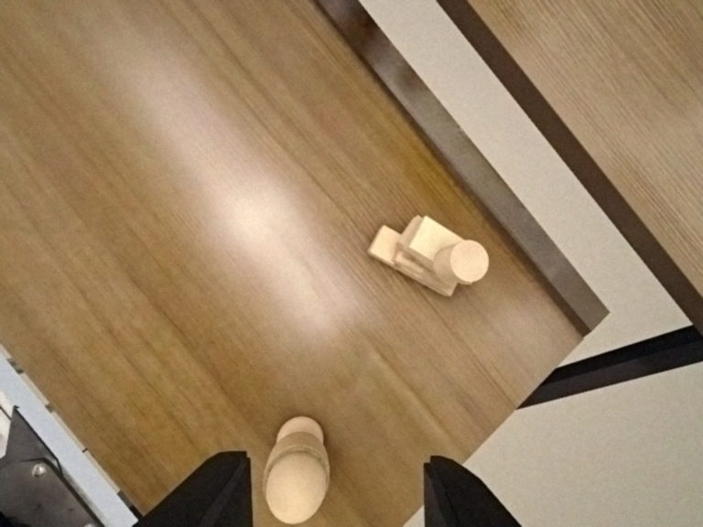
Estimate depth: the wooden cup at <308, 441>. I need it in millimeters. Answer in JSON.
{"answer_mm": 212}

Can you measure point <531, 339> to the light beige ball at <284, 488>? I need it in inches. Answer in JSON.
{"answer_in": 10.4}

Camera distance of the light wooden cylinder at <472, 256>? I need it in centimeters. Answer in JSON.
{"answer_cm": 19.9}

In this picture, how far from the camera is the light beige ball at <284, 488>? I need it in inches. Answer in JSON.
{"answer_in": 7.1}

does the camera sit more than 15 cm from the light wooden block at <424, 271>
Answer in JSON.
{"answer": true}

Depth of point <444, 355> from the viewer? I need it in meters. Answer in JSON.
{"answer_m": 0.280}

